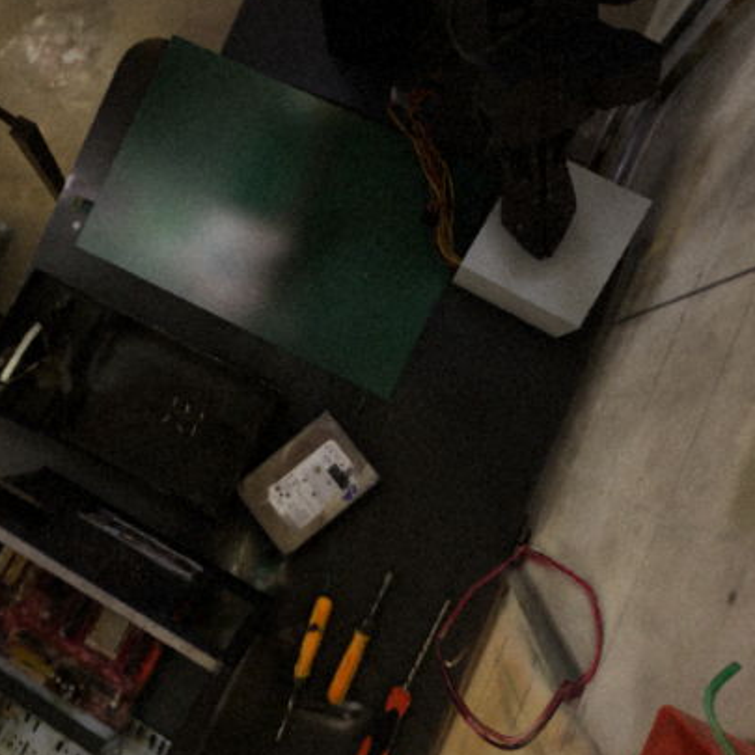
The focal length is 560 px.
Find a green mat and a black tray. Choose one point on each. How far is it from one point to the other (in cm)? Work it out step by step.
Green mat: pixel (176, 205), depth ≈ 70.9 cm
Black tray: pixel (69, 396), depth ≈ 66.7 cm
Offset in the image plane ≈ 26.3 cm
Depth offset = 70.9 - 66.7 = 4.2 cm
Total distance = sqrt(offset in the image plane^2 + depth offset^2) = sqrt(26.3^2 + 4.2^2) = 26.6 cm
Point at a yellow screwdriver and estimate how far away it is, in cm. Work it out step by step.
Location: (308, 642)
Edges: (278, 741), (326, 598)
Size in the image = sqrt((326 - 278)^2 + (741 - 598)^2) = 151 px
True size ≈ 16.8 cm
Distance = focal length * true size / size in the image = 560 * 16.8 / 151 = 62.3 cm
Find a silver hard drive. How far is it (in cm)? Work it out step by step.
Location: (282, 502)
Edges: (259, 521), (354, 445)
Size in the image = sqrt((354 - 259)^2 + (521 - 445)^2) = 122 px
True size ≈ 13.9 cm
Distance = focal length * true size / size in the image = 560 * 13.9 / 122 = 63.8 cm
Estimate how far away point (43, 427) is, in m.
0.66
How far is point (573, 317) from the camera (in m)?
0.57
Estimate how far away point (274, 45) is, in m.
1.13
